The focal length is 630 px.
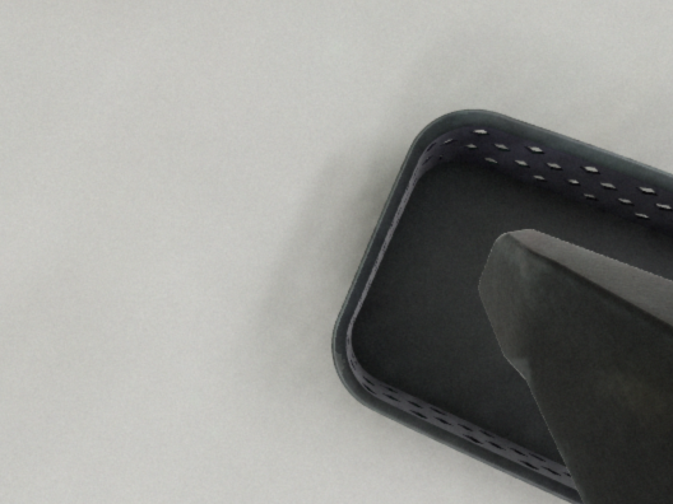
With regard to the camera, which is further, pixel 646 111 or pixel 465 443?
pixel 646 111

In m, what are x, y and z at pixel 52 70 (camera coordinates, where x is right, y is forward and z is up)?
(-0.169, 0.353, 0.108)

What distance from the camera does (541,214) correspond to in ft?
1.111

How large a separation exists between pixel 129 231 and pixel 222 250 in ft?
0.180

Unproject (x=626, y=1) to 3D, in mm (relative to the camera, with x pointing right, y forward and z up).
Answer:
(148, 353, 131)

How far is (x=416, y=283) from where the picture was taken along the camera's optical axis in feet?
1.102

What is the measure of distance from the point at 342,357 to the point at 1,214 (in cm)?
21.9

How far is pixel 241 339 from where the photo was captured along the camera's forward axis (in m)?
0.338

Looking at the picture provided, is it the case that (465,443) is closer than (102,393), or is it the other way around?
(465,443)

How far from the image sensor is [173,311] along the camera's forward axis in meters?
0.340

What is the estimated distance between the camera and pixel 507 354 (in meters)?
0.094

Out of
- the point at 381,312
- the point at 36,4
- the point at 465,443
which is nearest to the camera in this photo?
the point at 465,443

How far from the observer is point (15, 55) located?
0.354m

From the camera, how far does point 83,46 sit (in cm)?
35.4

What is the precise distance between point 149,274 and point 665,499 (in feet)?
1.004

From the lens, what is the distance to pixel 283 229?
0.343 meters

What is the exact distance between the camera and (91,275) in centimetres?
34.2

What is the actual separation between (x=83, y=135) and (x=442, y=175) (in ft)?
0.666

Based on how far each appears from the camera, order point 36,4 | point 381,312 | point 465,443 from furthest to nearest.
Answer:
point 36,4 > point 381,312 > point 465,443

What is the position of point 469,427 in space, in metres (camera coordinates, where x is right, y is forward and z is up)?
(0.061, 0.315, -0.083)

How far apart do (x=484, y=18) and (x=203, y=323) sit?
0.224 metres

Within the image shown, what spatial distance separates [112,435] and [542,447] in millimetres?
220
